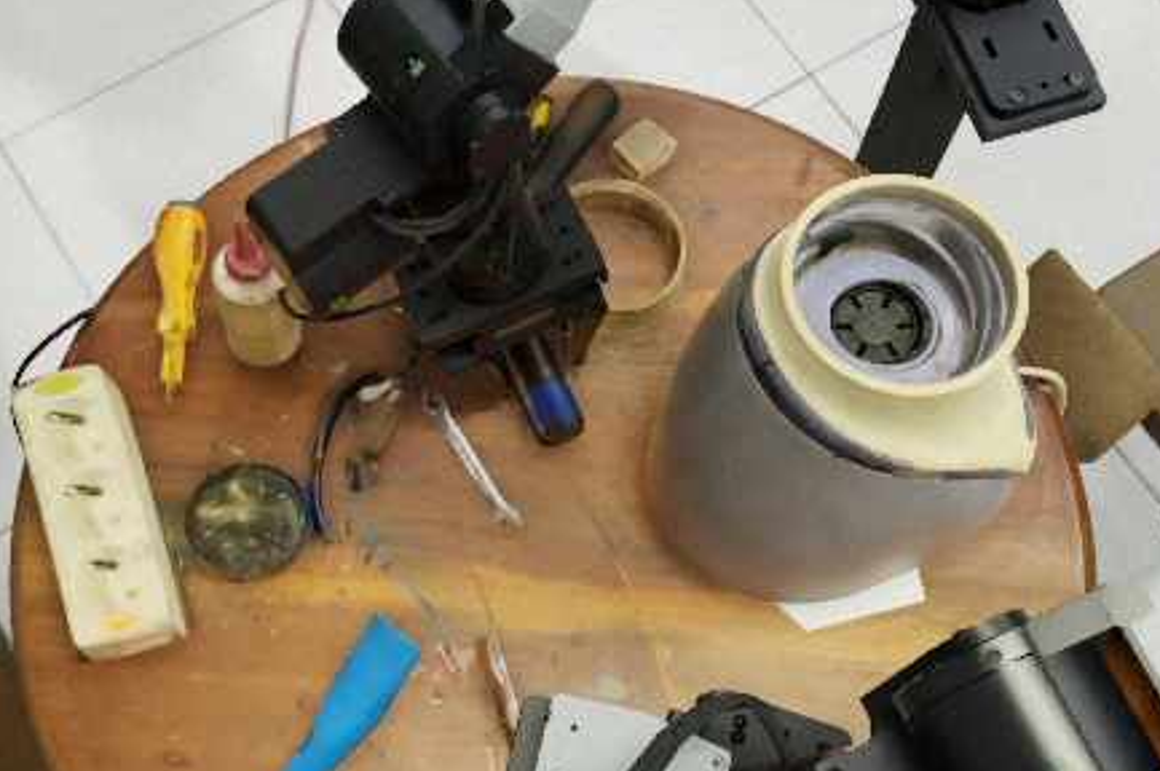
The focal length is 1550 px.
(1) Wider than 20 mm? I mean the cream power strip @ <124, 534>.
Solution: yes
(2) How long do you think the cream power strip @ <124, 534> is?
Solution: Around 163 mm, longest side.
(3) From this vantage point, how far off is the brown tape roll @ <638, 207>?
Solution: The depth is 917 mm.
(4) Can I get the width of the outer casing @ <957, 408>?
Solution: My estimate is 113 mm.
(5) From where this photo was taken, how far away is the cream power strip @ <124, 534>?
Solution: It's roughly 820 mm from the lens.
